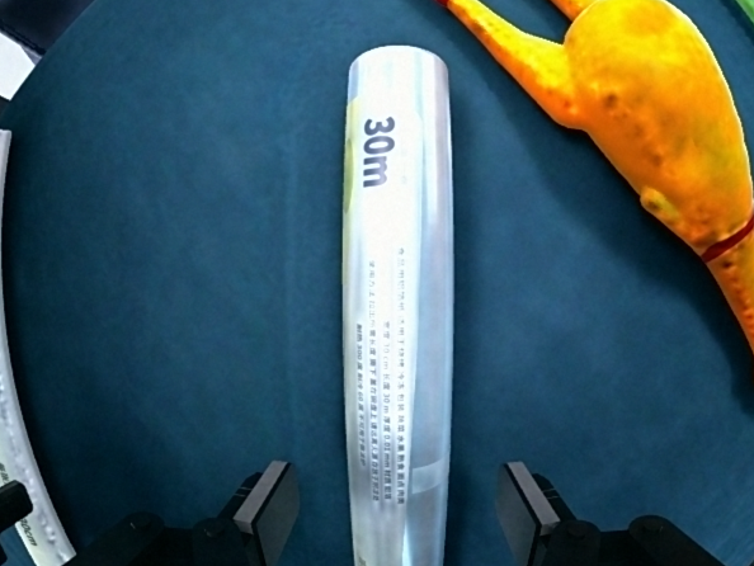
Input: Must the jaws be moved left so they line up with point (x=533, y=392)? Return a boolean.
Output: False
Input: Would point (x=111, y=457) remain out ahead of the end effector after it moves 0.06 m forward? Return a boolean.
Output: False
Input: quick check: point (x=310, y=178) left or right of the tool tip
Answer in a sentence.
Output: With respect to the fingers, point (x=310, y=178) is located on the left.
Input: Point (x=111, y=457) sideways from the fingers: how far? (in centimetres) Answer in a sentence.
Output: The lateral shift required before the jaws line up with point (x=111, y=457) is 16.1 cm left.
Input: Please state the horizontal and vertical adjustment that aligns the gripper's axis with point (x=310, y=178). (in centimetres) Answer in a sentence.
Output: The sideways and vertical offset from the gripper's axis to point (x=310, y=178) is 3.6 cm left and 11.1 cm up.
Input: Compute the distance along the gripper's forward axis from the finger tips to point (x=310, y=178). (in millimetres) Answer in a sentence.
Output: Along the gripper's pointing direction, point (x=310, y=178) lies ahead of the fingertips by 37 mm.
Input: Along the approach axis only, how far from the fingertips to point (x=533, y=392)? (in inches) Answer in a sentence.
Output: Along the gripper's pointing direction, point (x=533, y=392) lies ahead of the fingertips by 1.5 in.
